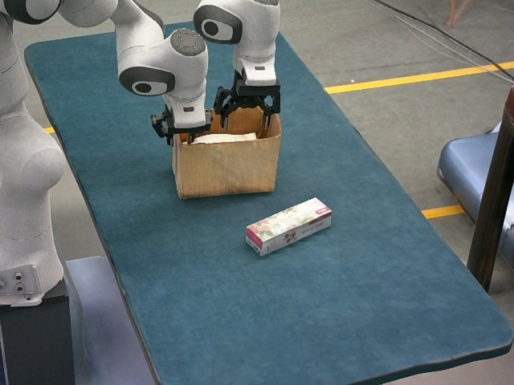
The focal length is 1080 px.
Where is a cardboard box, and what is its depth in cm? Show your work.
Pixel: (206, 163)
Endpoints: (173, 172), (278, 151)
Size in pixels = sqrt((278 - 173)^2 + (172 - 151)^2) = 107 px
Real size: about 24.7 cm
Distance = focal length * real size / size in pixels = 1080 * 24.7 / 107 = 249.3 cm
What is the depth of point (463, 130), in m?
4.087
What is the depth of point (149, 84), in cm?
212.5
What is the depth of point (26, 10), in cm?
176.5
